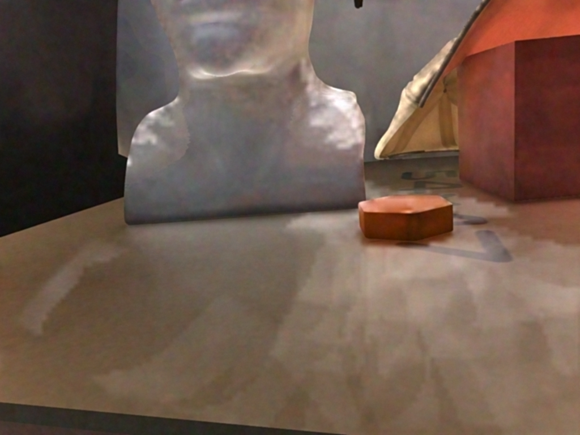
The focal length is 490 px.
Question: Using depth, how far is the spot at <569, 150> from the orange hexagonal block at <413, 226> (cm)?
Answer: Around 13.4 cm.

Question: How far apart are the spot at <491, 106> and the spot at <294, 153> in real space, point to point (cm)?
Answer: Estimated: 13.8 cm.

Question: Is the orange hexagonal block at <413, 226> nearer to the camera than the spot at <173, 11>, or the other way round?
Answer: The orange hexagonal block at <413, 226> is the nearer one.

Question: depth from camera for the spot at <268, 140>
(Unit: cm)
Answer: 35.0 cm or so.

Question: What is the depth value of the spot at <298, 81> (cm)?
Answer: Its depth is about 36.5 cm.

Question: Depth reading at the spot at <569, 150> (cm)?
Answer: About 30.7 cm from the camera.

